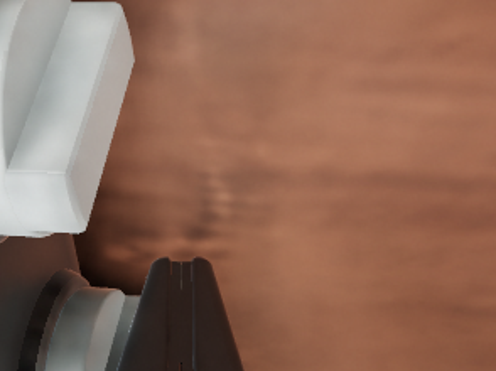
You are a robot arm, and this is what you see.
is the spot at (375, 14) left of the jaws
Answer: No
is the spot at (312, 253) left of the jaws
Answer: No
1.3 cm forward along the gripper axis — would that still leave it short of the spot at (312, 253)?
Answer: Yes
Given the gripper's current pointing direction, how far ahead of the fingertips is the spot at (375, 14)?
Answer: Looks like 2.1 cm.
